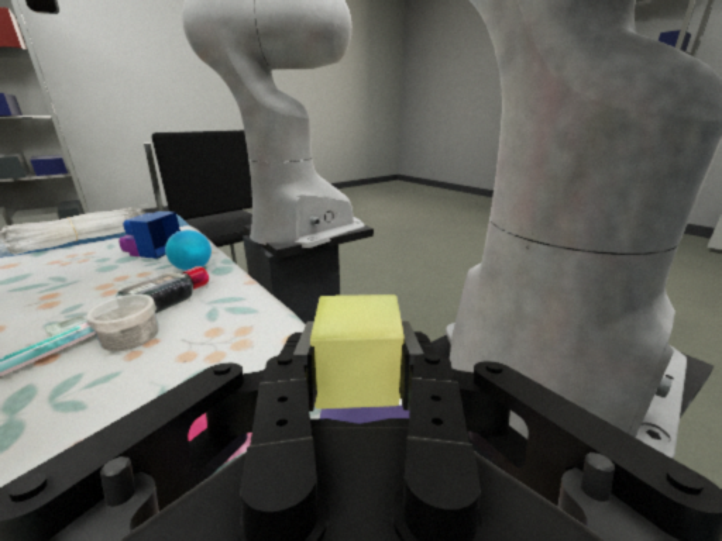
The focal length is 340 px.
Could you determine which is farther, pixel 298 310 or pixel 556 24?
pixel 298 310

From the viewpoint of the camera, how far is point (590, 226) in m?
0.183

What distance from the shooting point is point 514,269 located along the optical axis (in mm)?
219

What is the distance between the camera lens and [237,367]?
0.108m

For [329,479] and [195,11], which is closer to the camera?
[329,479]

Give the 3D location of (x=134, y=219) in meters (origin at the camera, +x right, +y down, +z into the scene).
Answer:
(-0.370, -0.084, 0.559)

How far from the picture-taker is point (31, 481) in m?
0.062

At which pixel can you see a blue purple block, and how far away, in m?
(147, 243), 0.559 m

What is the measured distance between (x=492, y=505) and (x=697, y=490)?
0.120ft

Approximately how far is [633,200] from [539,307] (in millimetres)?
76

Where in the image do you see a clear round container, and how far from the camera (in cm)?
(123, 336), 34.0 cm

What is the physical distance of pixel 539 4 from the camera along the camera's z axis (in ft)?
0.568

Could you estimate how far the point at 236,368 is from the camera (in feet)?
0.352

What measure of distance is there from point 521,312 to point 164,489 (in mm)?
207

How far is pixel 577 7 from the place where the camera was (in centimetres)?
17.1

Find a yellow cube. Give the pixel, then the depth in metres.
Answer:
(350, 330), 0.130 metres

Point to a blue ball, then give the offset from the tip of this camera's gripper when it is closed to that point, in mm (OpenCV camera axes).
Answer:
(186, 241), offset (-249, -76, 340)

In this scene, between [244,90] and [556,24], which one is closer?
[556,24]

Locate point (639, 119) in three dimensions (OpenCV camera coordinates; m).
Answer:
(0.130, -0.071, 0.159)

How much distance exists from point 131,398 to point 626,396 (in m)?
0.368

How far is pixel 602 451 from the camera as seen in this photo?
7.2 centimetres
